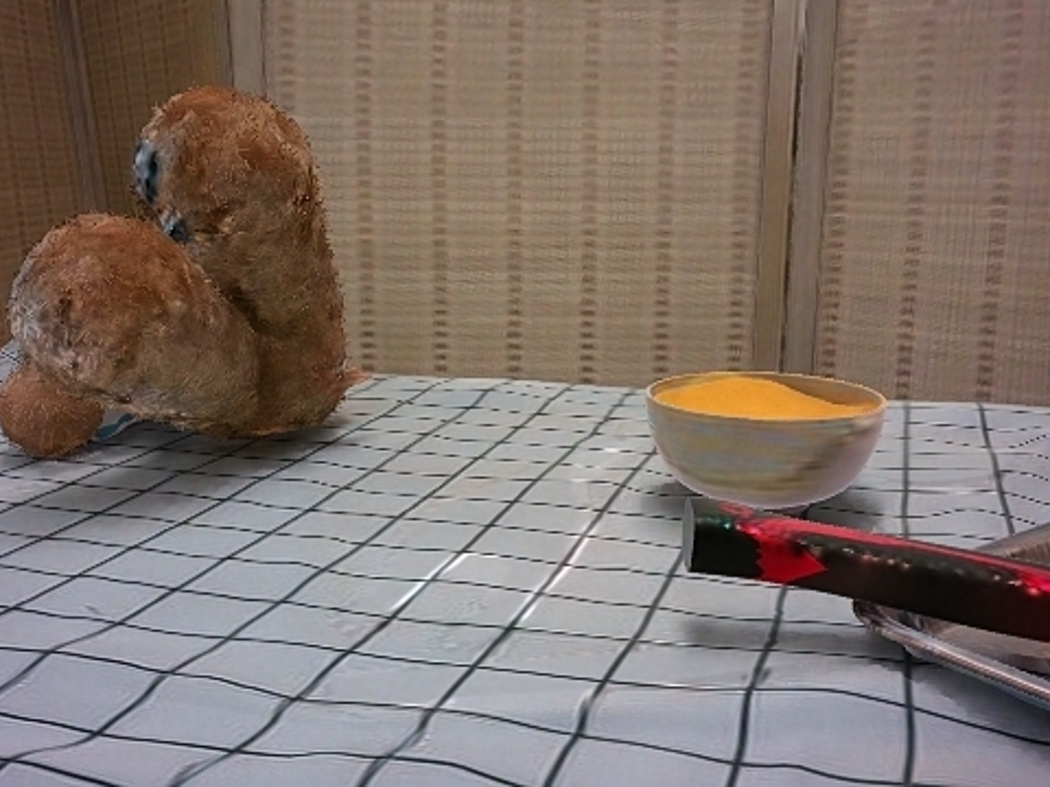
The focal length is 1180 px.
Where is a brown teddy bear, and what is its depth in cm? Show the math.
Location: (239, 245)
Endpoints: (6, 308), (325, 241)
Span in the image = sqrt((325 - 6)^2 + (308 - 241)^2) = 326 px
Real span ≈ 17.0 cm
Depth = focal length * real span / span in the image = 1180 * 17.0 / 326 = 61.5 cm
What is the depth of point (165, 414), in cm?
61.6
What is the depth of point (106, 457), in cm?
67.0
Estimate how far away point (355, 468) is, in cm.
65.2
